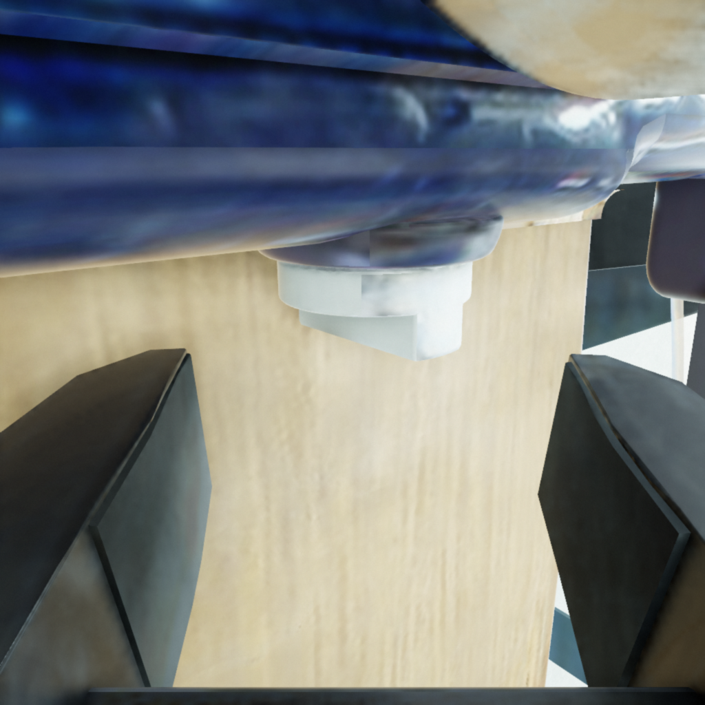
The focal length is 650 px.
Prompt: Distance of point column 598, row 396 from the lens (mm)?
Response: 67 mm.

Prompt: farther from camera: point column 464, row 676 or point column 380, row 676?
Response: Point column 464, row 676.

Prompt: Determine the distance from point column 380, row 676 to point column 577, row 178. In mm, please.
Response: 123 mm.

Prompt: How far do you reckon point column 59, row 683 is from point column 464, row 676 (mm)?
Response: 159 mm.

